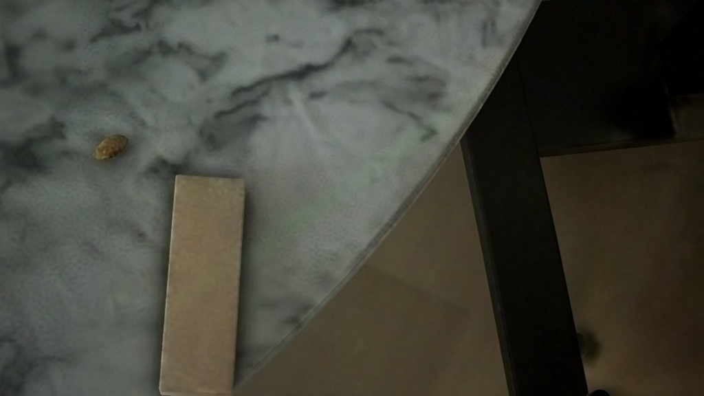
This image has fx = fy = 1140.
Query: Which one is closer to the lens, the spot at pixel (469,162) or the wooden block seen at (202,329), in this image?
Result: the wooden block seen at (202,329)
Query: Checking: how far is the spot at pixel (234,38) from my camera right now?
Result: 437 mm
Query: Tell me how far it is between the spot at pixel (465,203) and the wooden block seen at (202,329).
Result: 849 mm
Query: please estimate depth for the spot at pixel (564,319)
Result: 1094 mm
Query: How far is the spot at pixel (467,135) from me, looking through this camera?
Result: 1136 mm
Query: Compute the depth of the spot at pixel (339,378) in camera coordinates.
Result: 1152 mm
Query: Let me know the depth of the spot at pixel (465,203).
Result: 1220 mm
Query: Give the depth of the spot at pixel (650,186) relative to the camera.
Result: 1251 mm
